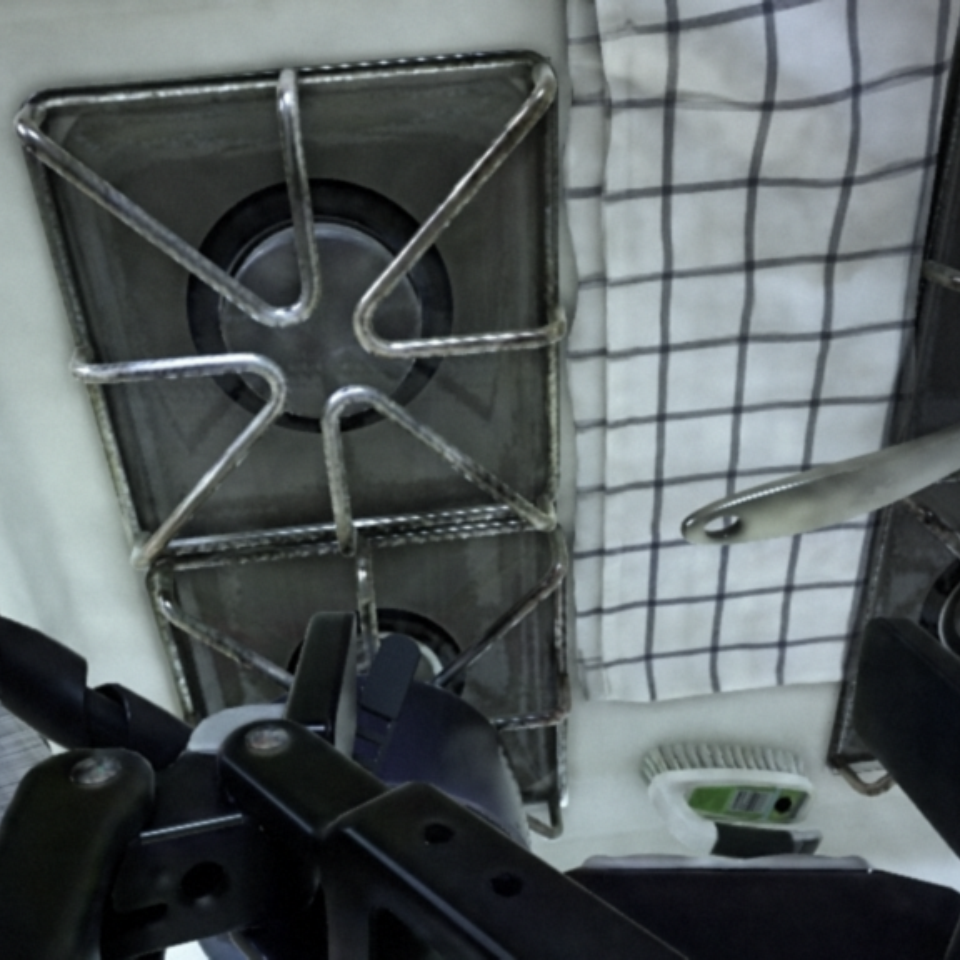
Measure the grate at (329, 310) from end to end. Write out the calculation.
Physical size ≈ 22.0 cm
Opposite edges: (71, 331), (559, 292)
Apparent size = √((559 - 71)² + (331 - 292)²) = 490 px
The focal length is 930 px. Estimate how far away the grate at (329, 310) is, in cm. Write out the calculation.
Distance = focal length · physical size / apparent size = 930 · 22.0 / 490 = 41.8 cm
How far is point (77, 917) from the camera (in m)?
0.082
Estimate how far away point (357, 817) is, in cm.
8.9
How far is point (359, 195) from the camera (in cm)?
41.2
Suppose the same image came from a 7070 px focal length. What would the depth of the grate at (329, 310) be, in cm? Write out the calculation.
Distance = focal length · physical size / apparent size = 7070 · 22.0 / 490 = 317.4 cm
